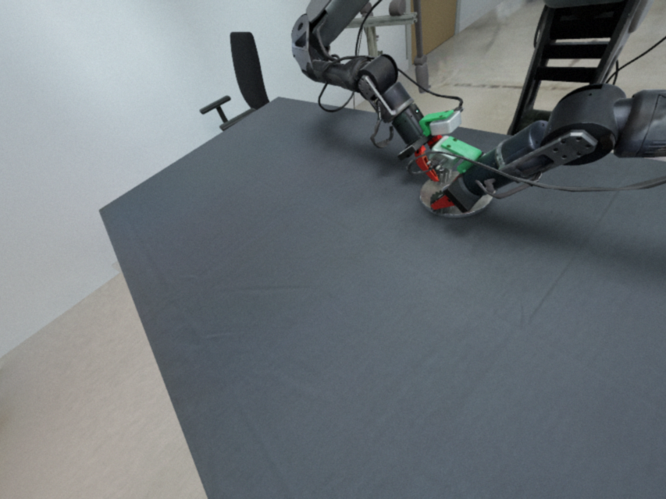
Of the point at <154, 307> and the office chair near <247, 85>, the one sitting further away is the office chair near <247, 85>.
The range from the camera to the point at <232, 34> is 163.9 centimeters.
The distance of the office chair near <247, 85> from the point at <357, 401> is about 193.9 centimeters.
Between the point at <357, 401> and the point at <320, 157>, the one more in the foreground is the point at <357, 401>.
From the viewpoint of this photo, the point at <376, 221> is 58.5 centimeters away.
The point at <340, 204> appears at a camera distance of 65.0 centimeters.
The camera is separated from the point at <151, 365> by 153.4 centimeters.
